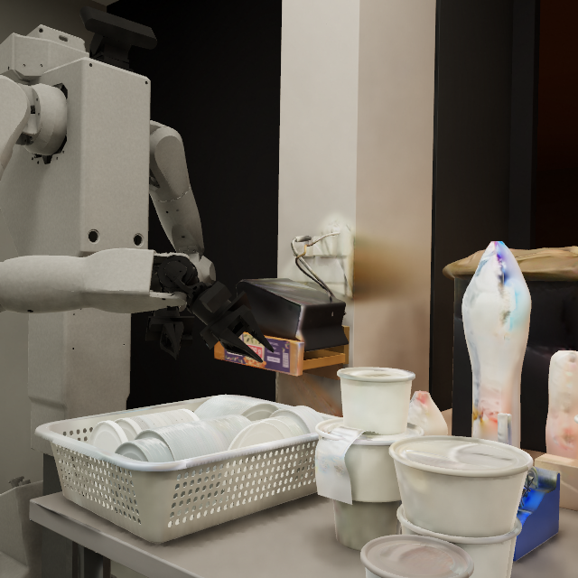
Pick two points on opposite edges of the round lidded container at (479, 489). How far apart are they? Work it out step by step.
Actual size ≈ 13.5 cm
Edges: (397, 480), (521, 492)
Size in the image = √((521 − 397)² + (492 − 480)²) = 125 px
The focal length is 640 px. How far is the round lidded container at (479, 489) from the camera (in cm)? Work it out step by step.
Distance = focal length × actual size / size in the image = 640 × 13.5 / 125 = 69.1 cm
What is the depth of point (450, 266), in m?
1.41
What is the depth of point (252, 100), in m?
2.77
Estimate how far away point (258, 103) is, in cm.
274.3
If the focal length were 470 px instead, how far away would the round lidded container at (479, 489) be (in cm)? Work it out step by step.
Distance = focal length × actual size / size in the image = 470 × 13.5 / 125 = 50.8 cm
